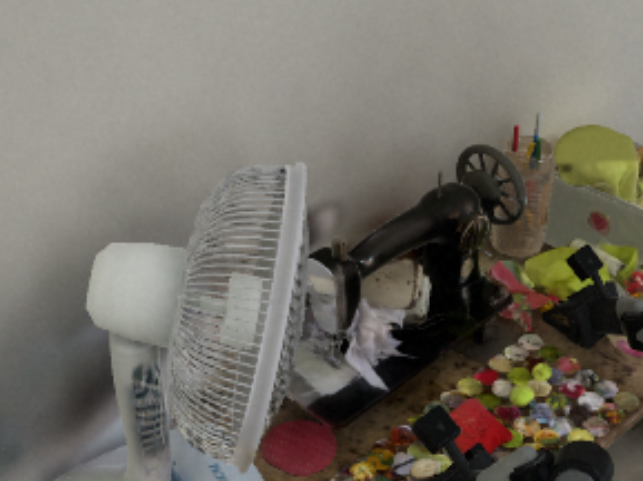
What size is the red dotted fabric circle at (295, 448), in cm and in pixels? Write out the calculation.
Actual span ≈ 10.0 cm
Edge pixels: (262, 448), (335, 448)
Apparent span = 335 - 262 = 73 px
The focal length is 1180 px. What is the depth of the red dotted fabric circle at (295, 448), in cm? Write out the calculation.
Distance = focal length · actual span / apparent span = 1180 · 10.0 / 73 = 161.6 cm
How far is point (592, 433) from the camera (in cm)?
163.9
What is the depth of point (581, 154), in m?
1.929
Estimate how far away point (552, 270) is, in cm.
187.5
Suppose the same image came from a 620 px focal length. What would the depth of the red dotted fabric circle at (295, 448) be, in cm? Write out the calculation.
Distance = focal length · actual span / apparent span = 620 · 10.0 / 73 = 84.9 cm
